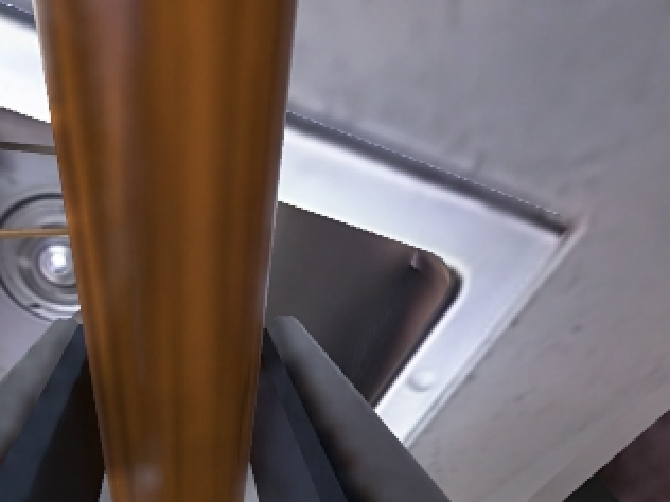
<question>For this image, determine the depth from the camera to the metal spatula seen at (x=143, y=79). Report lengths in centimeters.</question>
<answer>3.6 centimeters.</answer>
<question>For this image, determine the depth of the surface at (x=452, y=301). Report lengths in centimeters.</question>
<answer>20.7 centimeters.</answer>
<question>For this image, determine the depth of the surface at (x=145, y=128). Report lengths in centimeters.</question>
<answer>3.8 centimeters.</answer>
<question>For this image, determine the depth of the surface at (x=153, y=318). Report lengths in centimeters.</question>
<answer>4.6 centimeters.</answer>
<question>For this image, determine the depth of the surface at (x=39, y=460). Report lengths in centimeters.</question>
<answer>3.4 centimeters.</answer>
